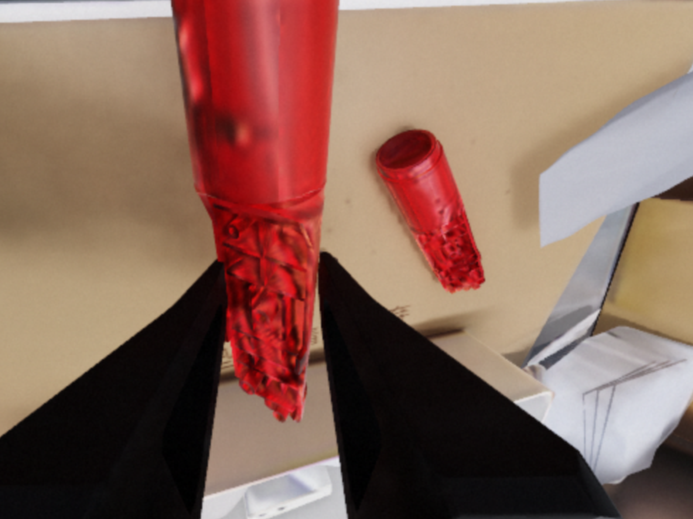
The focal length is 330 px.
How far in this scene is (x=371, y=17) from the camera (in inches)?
5.70

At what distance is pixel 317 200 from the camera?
7.9 cm

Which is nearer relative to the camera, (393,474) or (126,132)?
(393,474)

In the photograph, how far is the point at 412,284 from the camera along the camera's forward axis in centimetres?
29.3

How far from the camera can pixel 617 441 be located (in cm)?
48.0

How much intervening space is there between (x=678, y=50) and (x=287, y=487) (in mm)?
458

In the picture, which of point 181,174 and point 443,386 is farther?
point 181,174

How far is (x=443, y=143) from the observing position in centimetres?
21.3

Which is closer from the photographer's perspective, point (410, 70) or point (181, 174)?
point (181, 174)

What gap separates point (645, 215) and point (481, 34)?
279 mm

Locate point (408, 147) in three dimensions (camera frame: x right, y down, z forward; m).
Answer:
(0.033, -0.069, 0.197)

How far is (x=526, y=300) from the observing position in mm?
389

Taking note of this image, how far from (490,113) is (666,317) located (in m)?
0.363

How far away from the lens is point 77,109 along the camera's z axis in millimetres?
111

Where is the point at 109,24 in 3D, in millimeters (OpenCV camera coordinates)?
(-93, -92, 99)

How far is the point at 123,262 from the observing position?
16.6cm

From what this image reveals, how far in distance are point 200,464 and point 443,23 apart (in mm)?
206
